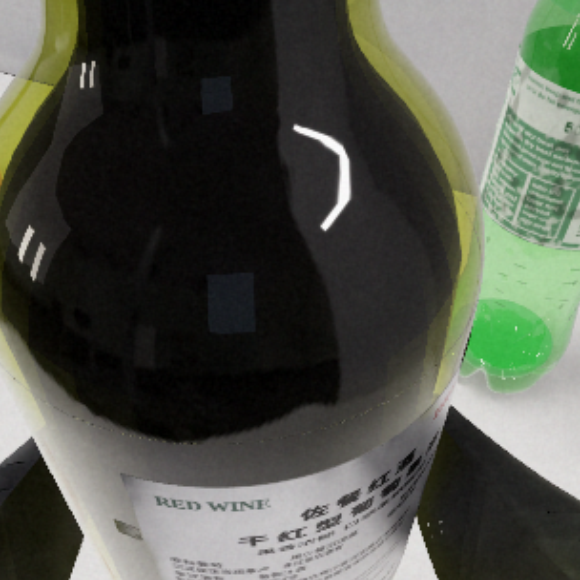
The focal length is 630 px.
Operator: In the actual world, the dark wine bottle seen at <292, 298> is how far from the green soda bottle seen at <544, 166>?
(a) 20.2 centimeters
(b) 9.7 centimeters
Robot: (a) 20.2 centimeters
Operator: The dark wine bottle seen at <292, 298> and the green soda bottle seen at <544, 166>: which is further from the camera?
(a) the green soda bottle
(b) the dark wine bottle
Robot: (a) the green soda bottle
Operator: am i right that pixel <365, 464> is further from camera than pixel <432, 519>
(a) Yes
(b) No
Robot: (b) No
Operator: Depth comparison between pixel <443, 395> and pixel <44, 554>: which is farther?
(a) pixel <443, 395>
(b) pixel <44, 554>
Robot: (b) pixel <44, 554>
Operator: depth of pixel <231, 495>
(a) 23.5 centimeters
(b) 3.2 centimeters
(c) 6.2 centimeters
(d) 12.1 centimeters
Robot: (c) 6.2 centimeters
